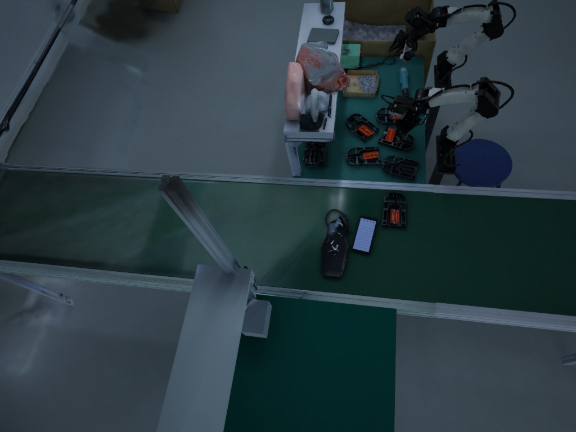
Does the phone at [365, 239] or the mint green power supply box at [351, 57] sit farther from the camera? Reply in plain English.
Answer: The mint green power supply box sits farther back.
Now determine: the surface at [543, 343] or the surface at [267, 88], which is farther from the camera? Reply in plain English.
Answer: The surface at [267, 88], by depth.
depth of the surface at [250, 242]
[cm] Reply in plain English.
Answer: Roughly 178 cm.
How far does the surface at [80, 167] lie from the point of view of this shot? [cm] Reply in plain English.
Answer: The depth is 209 cm.
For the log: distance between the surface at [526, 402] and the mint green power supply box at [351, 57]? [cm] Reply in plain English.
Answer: Around 206 cm, point to point.
